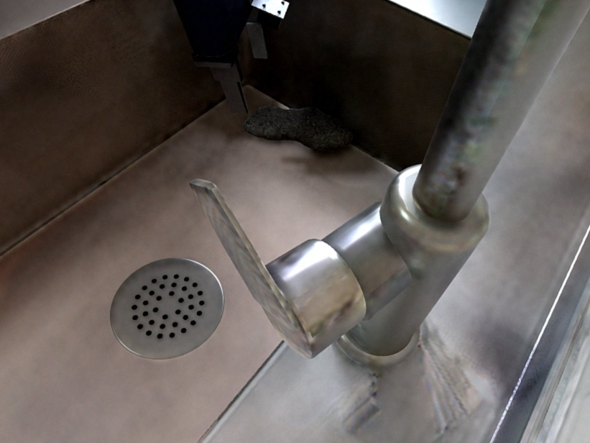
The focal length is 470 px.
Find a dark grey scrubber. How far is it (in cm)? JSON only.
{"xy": [268, 121], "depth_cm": 62.4}
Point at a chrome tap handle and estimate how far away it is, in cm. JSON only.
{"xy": [308, 291], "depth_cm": 16.6}
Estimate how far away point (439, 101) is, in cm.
53.3
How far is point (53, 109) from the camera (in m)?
0.471
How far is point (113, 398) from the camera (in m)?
0.427
